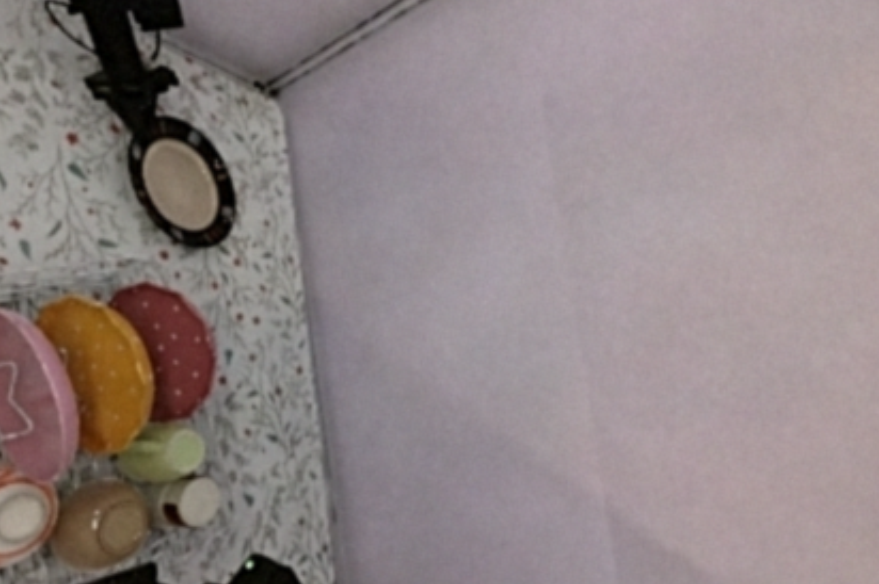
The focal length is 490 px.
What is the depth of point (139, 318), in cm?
67.8
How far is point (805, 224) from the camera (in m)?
0.616
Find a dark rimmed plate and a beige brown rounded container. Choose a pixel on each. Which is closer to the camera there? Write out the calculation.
Dark rimmed plate: at (195, 209), depth ≈ 86.9 cm
Beige brown rounded container: at (114, 510), depth ≈ 60.0 cm
Comparison: 60.0 < 86.9
Closer to the camera: beige brown rounded container
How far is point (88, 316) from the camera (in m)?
0.585
